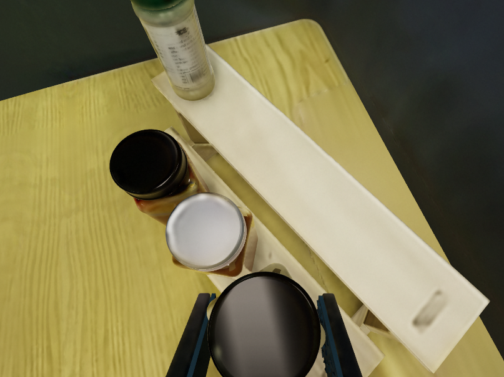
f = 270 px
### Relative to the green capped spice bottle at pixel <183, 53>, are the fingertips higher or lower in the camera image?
lower

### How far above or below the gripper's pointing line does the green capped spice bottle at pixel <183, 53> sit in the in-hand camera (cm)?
13.2 centimetres up

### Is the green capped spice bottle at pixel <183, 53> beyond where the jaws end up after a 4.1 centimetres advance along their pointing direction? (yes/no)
yes

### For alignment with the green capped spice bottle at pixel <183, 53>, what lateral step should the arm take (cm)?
5.4 centimetres left

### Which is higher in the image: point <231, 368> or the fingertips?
the fingertips

